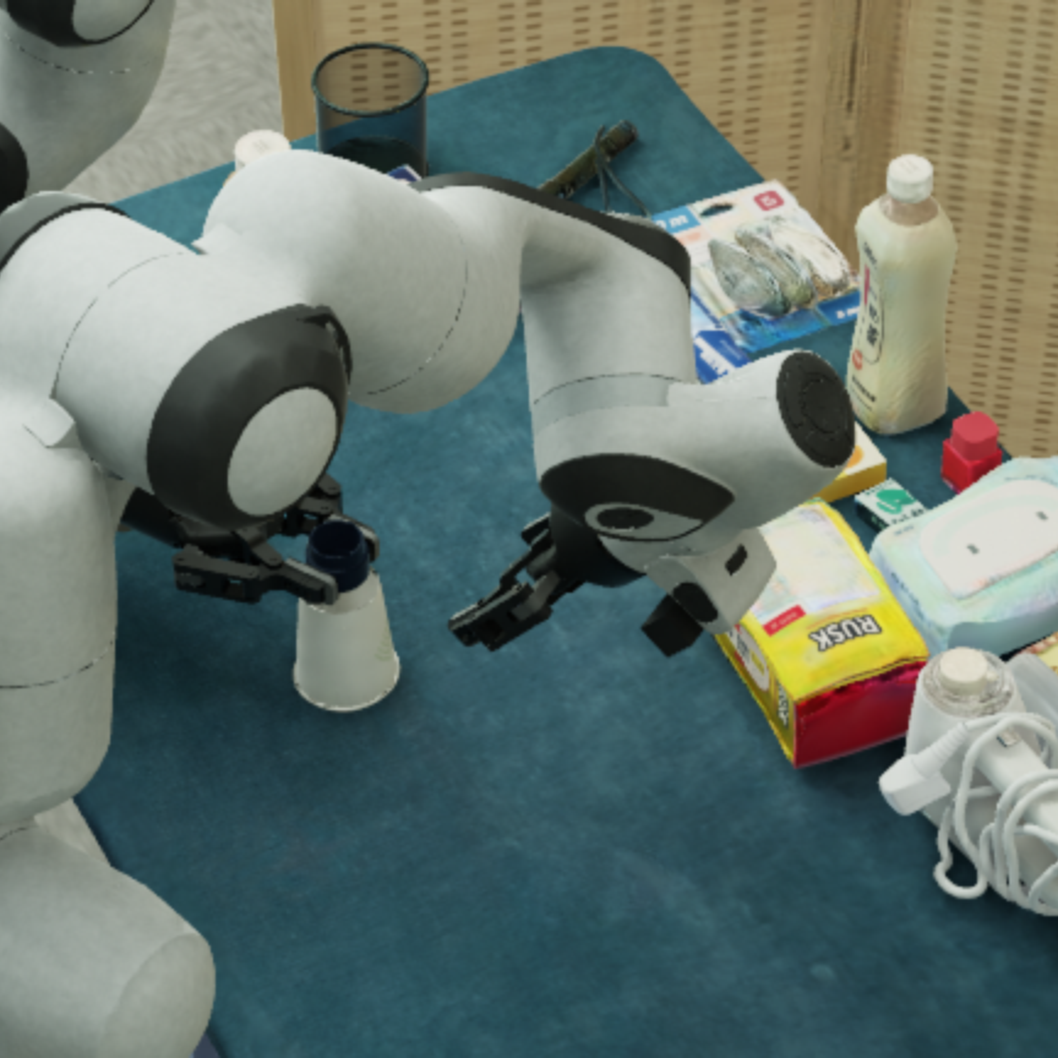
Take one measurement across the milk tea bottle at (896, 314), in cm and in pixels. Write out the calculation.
Physical size ~ 6.1 cm
Edges: (859, 313), (944, 317)
Size in pixels = sqrt((944 - 859)**2 + (317 - 313)**2) = 85 px
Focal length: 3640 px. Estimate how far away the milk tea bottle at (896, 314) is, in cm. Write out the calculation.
Depth = focal length * physical size / size in pixels = 3640 * 6.1 / 85 = 261.2 cm
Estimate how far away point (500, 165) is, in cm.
284.9
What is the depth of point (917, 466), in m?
2.593
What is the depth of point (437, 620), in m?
2.497
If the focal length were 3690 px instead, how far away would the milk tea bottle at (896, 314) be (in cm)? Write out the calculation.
Depth = focal length * physical size / size in pixels = 3690 * 6.1 / 85 = 264.8 cm
